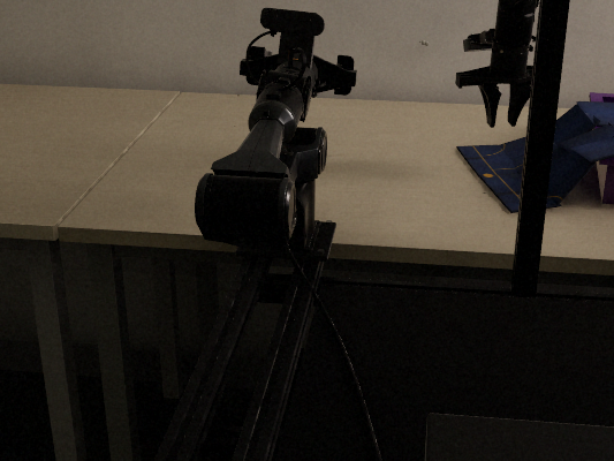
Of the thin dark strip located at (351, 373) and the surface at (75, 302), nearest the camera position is the thin dark strip located at (351, 373).
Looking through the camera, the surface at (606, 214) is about 1.43 meters away.
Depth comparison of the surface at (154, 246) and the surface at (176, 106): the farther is the surface at (176, 106).
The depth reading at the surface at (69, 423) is 1.59 meters.
